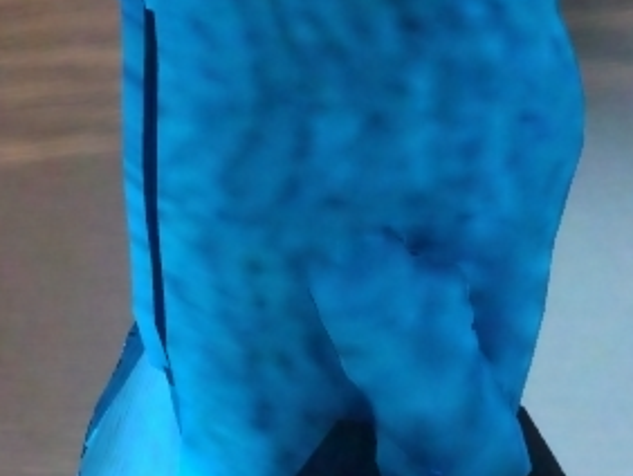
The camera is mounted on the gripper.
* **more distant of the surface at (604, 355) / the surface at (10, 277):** The surface at (10, 277).
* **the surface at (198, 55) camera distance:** 8.1 cm.
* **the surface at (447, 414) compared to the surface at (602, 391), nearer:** The surface at (447, 414).
